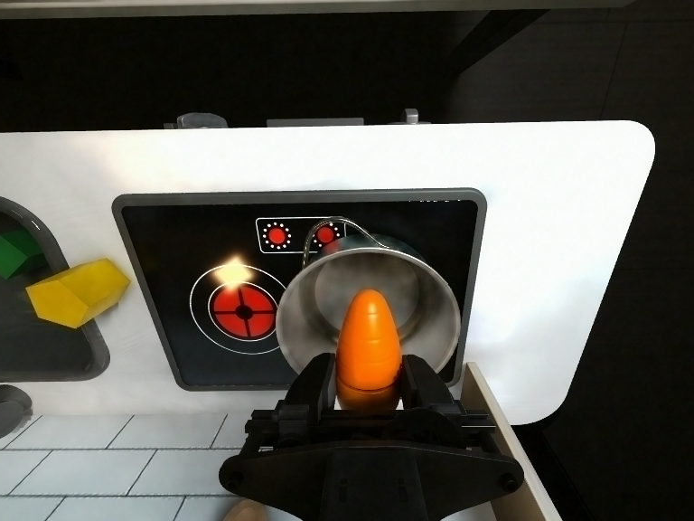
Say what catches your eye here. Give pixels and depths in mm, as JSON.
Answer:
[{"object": "yellow block", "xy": [70, 305], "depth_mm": 207}, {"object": "faucet", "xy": [6, 416], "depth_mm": 284}, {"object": "carrot", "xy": [377, 345], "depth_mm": 132}]

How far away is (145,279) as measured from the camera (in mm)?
238

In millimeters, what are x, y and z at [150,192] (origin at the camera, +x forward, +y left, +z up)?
(212, 141, 50)

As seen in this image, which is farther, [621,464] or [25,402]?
[621,464]

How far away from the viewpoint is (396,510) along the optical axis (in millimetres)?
71

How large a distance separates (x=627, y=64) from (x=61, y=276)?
3.410 ft

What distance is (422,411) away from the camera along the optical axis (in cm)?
9.7

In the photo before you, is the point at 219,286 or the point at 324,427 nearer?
the point at 324,427

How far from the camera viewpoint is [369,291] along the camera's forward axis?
0.454 feet

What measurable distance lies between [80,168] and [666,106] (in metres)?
1.09

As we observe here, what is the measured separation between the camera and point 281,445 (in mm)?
105

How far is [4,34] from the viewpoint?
26.27 inches

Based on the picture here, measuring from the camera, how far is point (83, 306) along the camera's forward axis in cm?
20.7

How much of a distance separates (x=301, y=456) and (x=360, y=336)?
0.05 metres

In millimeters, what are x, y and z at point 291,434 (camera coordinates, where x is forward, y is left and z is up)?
(105, 20, -65)

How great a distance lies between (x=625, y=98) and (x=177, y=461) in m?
1.06

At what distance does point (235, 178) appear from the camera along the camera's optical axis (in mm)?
204

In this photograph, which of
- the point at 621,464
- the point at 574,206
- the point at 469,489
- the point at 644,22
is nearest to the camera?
the point at 469,489
